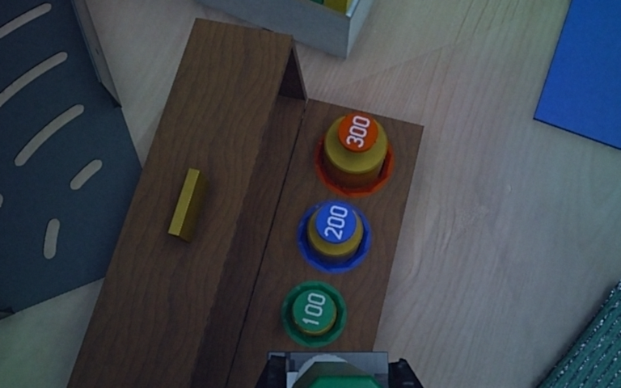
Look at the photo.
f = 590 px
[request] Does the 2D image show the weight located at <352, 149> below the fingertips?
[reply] No.
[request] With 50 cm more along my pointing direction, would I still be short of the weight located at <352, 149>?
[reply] No.
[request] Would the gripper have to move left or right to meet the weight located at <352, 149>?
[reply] right
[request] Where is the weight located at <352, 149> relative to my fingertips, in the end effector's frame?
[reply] 1.6 cm to the right, 3.3 cm down and 19.0 cm forward.
